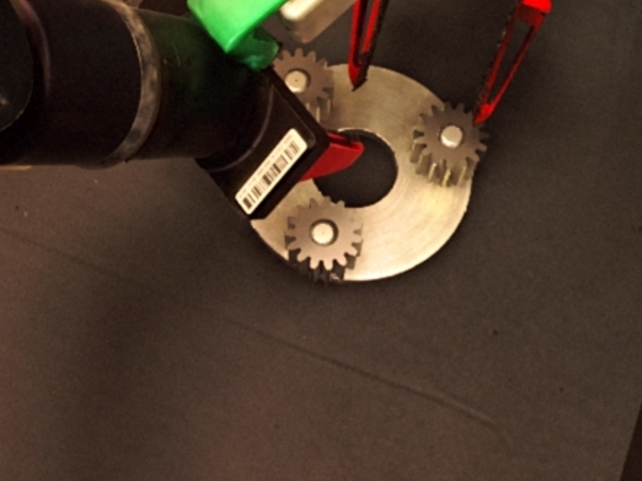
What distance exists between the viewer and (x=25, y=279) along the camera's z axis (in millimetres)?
467

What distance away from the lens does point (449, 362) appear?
455mm

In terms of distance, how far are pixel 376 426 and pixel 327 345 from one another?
52mm

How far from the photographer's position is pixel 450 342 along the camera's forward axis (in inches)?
18.08

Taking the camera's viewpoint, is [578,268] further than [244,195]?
Yes

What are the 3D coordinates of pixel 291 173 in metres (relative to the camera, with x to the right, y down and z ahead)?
(-0.012, -0.027, 0.343)

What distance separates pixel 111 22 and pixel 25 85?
0.051 metres

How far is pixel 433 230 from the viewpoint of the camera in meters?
0.473

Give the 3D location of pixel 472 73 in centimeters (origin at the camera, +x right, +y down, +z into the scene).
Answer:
(9.4, -10.3, 51.8)

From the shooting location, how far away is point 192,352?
0.455 metres

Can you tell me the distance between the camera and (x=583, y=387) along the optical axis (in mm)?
452

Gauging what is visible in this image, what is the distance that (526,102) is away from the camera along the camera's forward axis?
512 millimetres

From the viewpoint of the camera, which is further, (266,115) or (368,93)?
(368,93)

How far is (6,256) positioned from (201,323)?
0.119m

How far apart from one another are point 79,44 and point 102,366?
0.237 m

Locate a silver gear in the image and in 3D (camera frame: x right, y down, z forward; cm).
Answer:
(297,244), at (-1.3, 0.2, 44.1)

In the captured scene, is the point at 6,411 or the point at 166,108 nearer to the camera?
the point at 166,108

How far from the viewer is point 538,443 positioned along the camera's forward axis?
1.447 feet
